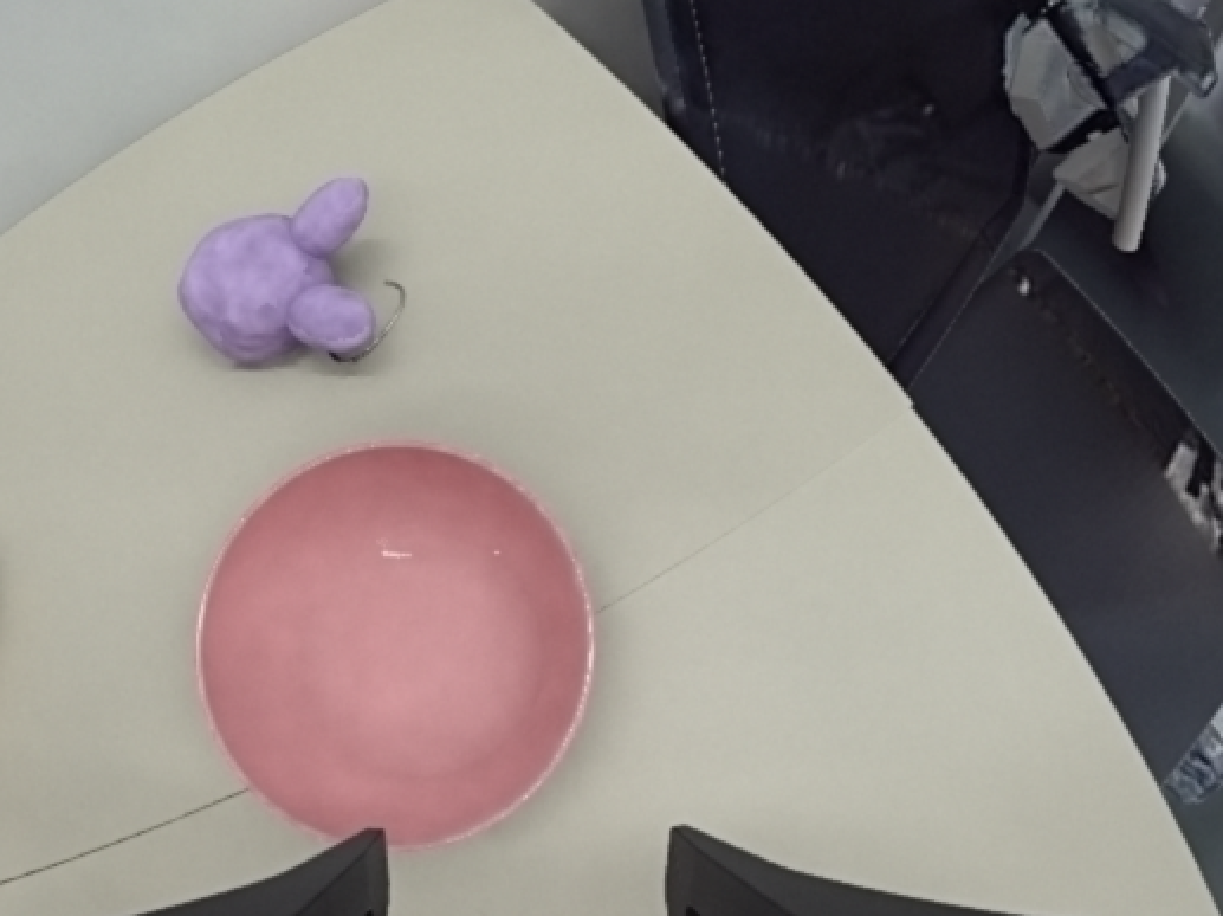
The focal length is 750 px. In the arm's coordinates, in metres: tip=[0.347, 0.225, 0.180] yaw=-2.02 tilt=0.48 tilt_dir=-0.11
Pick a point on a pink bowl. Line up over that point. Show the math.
Pink bowl: at (441, 718)
Going straight down, the gripper lands at: (592, 787)
Gap right in the picture ≈ -0.052 m
Gap up in the picture ≈ 0.026 m
Picture right, in the arm's axes = (cos(yaw), sin(yaw)) = (cos(-2.02), sin(-2.02)) = (-0.434, -0.901)
Picture up, in the arm's axes = (-sin(yaw), cos(yaw)) = (0.901, -0.434)
Move = gap right * picture right + gap up * picture up = -0.052 * (-0.434, -0.901) + 0.026 * (0.901, -0.434) = (0.046, 0.036) m
New position = tip + move = (0.347, 0.225) + (0.046, 0.036) = (0.393, 0.261) m
Length of the move = sqrt(0.046^2 + 0.036^2) = 0.058 m
Lined up to begin with (within 0.02 m)? 0.058 >= 0.02, so no
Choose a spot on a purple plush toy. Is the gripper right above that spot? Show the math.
Purple plush toy: at (249, 278)
Going straight down, the gripper lands at: (592, 787)
Gap right in the picture ≈ -0.131 m
Gap up in the picture ≈ 0.196 m
Picture right, in the arm's axes = (cos(yaw), sin(yaw)) = (cos(-2.02), sin(-2.02)) = (-0.434, -0.901)
Picture up, in the arm's axes = (-sin(yaw), cos(yaw)) = (0.901, -0.434)
Move = gap right * picture right + gap up * picture up = -0.131 * (-0.434, -0.901) + 0.196 * (0.901, -0.434) = (0.233, 0.033) m
New position = tip + move = (0.347, 0.225) + (0.233, 0.033) = (0.580, 0.258) m
Length of the move = sqrt(0.233^2 + 0.033^2) = 0.235 m
Lined up (within 0.02 m)? 0.235 >= 0.02, so no
